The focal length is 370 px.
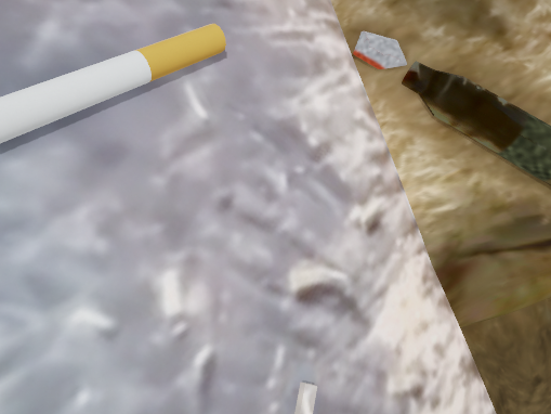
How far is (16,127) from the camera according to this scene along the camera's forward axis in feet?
0.224

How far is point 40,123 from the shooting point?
72mm

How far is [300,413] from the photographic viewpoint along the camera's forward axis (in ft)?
0.312

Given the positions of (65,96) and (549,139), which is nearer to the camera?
(65,96)

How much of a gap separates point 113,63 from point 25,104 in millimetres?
20

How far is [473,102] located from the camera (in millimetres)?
472

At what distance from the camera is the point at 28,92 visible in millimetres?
69

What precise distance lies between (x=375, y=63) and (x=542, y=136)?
0.746 feet

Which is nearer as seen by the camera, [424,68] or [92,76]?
[92,76]

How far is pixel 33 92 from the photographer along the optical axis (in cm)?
7.0

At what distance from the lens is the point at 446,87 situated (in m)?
0.482

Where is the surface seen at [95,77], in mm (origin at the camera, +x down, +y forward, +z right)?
(-28, 76, -38)

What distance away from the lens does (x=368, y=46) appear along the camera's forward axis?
512mm

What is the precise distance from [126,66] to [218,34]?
2.7cm

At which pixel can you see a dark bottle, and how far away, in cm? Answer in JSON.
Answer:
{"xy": [454, 106], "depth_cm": 48.1}

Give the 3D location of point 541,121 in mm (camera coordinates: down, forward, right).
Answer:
(-106, 466, 331)

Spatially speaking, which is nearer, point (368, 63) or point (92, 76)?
point (92, 76)
